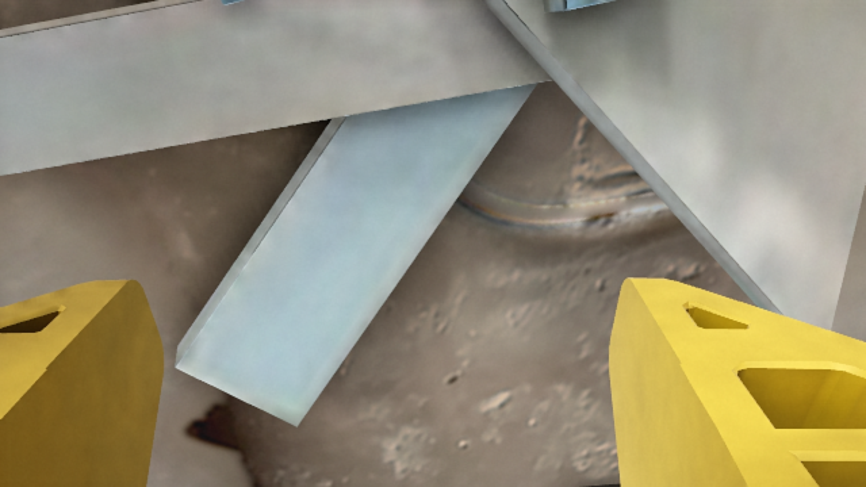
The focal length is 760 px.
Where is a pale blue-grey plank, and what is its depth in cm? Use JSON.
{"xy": [257, 332], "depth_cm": 26.8}
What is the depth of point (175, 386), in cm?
29.9
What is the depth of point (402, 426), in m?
0.331
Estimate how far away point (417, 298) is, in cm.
30.5
